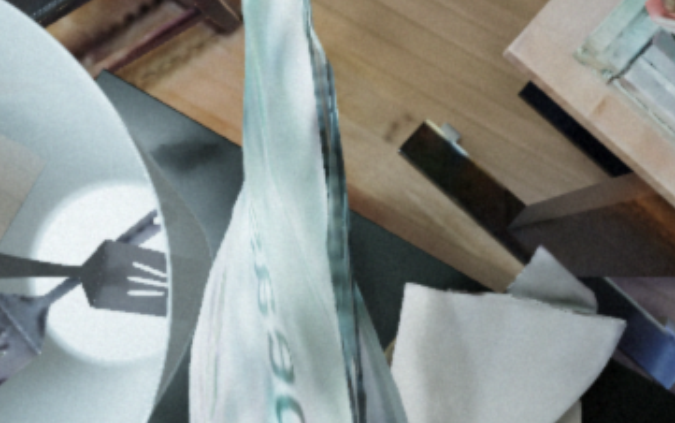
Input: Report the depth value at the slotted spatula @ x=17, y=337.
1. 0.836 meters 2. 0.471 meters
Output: 2.
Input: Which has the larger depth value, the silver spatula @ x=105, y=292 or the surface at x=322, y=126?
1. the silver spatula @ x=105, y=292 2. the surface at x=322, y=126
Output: 1.
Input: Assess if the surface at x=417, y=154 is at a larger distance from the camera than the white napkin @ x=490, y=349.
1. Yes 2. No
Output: 1.
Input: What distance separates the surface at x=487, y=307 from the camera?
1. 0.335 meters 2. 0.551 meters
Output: 2.
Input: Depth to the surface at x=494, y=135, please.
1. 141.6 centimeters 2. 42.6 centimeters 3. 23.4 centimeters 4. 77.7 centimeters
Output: 1.
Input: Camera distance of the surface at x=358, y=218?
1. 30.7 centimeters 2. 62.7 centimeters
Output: 2.
